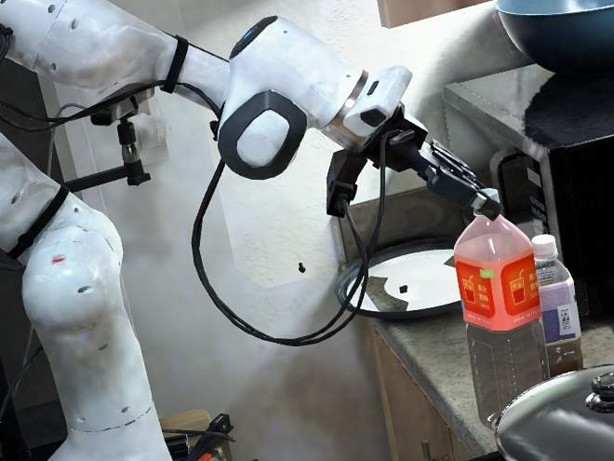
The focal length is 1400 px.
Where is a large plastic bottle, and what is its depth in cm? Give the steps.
Pixel: (510, 324)
Edges: (466, 324), (541, 313)
Size in the image = √((541 − 466)² + (324 − 313)²) = 76 px
Actual size ≈ 9.2 cm
Distance from the camera = focal length × actual size ÷ size in the image = 1400 × 9.2 ÷ 76 = 169.5 cm
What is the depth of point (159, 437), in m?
1.770
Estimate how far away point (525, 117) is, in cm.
211.0
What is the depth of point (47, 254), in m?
1.616
